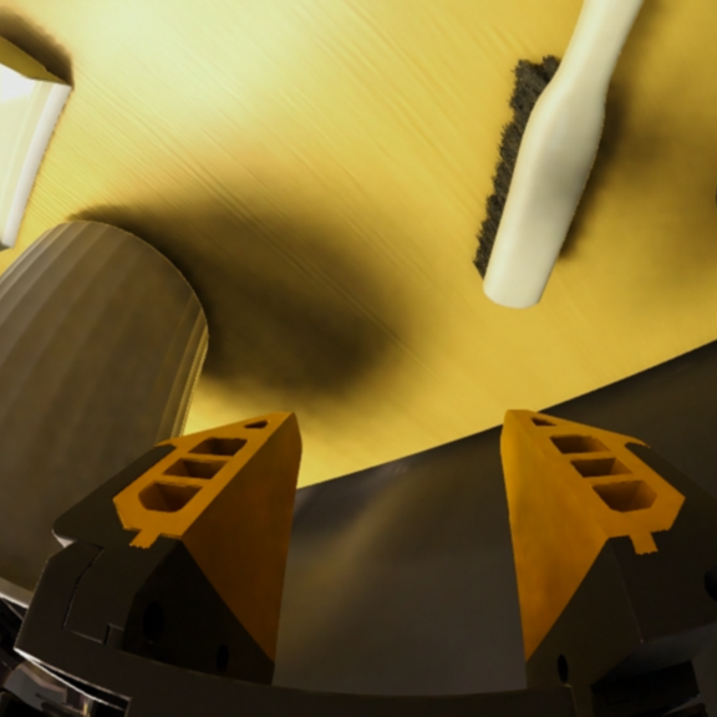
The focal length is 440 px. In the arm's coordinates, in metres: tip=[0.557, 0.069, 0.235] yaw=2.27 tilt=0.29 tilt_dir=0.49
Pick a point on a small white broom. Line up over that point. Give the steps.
Small white broom: pixel (537, 142)
Where the gripper would land: (427, 148)
Gap right in the image ≈ 0.051 m
Gap up in the image ≈ 0.030 m
Image right, in the arm's axes = (cos(yaw), sin(yaw)) = (cos(2.27), sin(2.27)) = (-0.644, 0.765)
Image up, in the arm's axes = (-sin(yaw), cos(yaw)) = (-0.765, -0.644)
Move = gap right × image right + gap up × image up = 0.051 × (-0.644, 0.765) + 0.030 × (-0.765, -0.644) = (-0.056, 0.020) m
Target = tip + move = (0.557, 0.069) + (-0.056, 0.020) = (0.501, 0.089) m
Distance to move = √((-0.056)² + 0.020²) = 0.059 m
Lined up before moving (within 0.02 m)? 0.059 ≥ 0.02, so no
